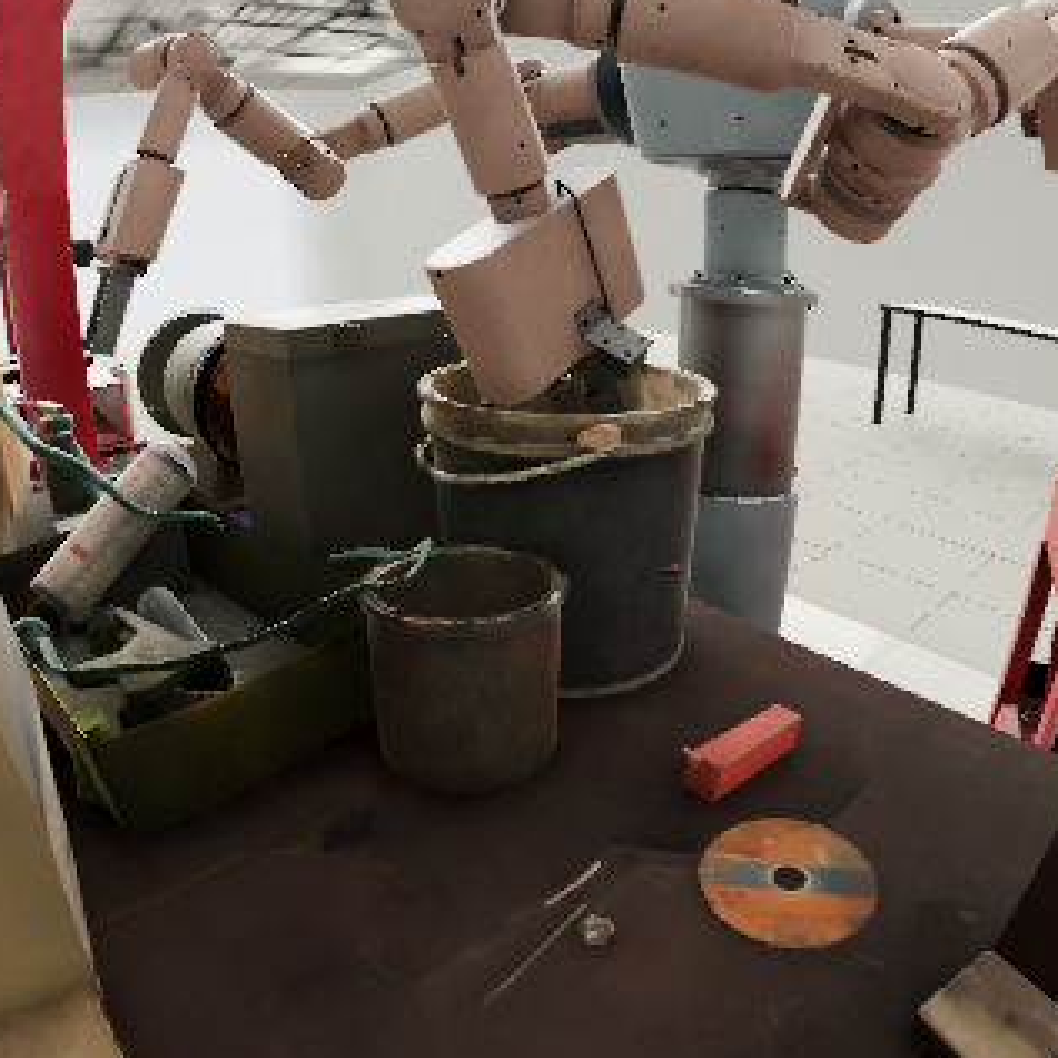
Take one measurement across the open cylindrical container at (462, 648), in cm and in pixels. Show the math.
Actual span ~ 14.3 cm
Endpoints: (462, 548), (462, 790)
Span in pixels = 790 - 548 = 242 px
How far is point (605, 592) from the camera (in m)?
0.474
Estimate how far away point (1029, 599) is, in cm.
92.1
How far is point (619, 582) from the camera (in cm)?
47.3
